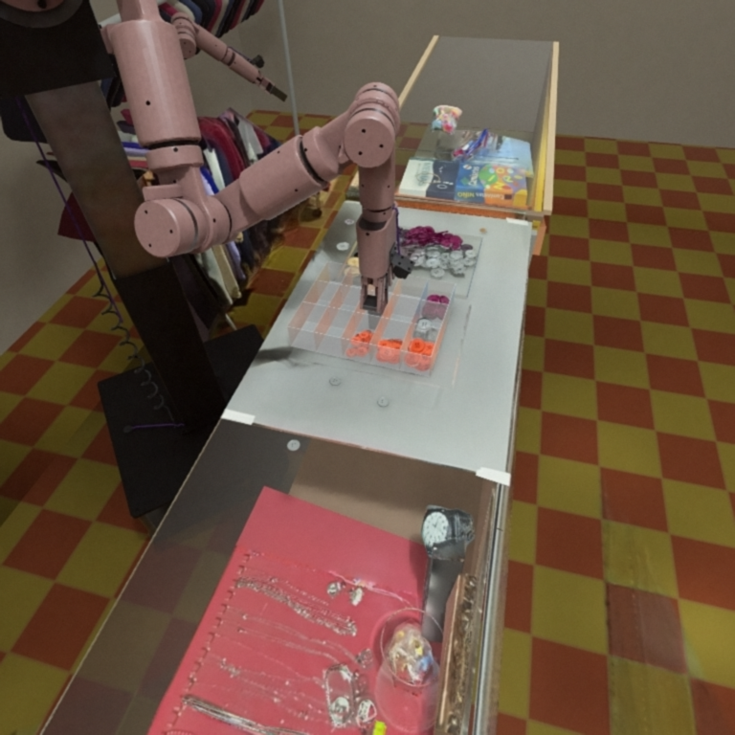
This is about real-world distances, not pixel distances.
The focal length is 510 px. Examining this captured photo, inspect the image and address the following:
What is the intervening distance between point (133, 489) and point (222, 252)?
97.5 centimetres

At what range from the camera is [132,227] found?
1111 millimetres

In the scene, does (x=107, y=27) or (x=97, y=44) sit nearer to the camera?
(x=97, y=44)

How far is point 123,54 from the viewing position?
0.563 meters

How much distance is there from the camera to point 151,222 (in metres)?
0.595

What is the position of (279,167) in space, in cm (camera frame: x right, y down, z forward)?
(-10.4, -23.7, 60.7)

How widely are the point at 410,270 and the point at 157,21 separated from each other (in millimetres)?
424

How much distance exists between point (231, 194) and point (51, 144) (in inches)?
20.63

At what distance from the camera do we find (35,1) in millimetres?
673

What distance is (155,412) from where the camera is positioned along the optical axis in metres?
1.637

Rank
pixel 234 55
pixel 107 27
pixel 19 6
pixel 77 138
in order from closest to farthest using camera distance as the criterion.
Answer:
pixel 19 6 < pixel 77 138 < pixel 107 27 < pixel 234 55

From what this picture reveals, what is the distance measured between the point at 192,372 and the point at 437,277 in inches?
32.37

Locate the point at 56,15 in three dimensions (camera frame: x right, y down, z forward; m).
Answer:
(-0.425, -0.481, 0.700)

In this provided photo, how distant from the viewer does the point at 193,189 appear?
0.624m

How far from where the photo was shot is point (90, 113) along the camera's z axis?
939 mm

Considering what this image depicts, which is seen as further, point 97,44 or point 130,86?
point 97,44

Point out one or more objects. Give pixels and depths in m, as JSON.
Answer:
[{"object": "clear divided box", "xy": [326, 322], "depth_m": 0.847}]

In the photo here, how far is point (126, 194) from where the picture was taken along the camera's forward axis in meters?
1.062
